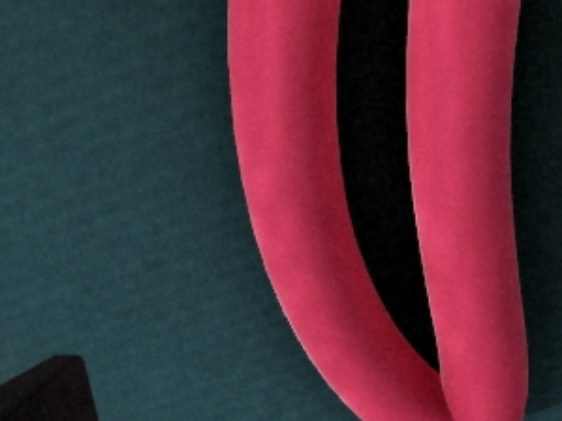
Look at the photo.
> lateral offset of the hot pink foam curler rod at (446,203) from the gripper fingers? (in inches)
In the left-right direction, the hot pink foam curler rod is displaced from the claw by 0.4 in to the right.
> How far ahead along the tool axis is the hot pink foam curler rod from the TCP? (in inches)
Ignoring sideways offset, the hot pink foam curler rod is ahead of the fingertips along the gripper's axis by 1.6 in.
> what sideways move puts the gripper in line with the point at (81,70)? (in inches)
With respect to the gripper tips, the lateral displacement of the point at (81,70) is 1.7 in to the left.
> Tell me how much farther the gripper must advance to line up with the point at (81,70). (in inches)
The forward distance from the fingertips along the tool axis to the point at (81,70) is 2.2 in.
